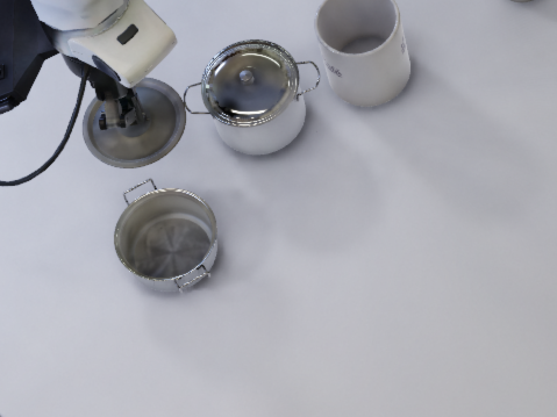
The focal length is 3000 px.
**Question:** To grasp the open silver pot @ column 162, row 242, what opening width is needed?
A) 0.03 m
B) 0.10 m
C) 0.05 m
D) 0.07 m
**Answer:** B) 0.10 m

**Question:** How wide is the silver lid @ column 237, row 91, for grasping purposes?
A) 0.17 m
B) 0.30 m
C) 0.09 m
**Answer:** C) 0.09 m

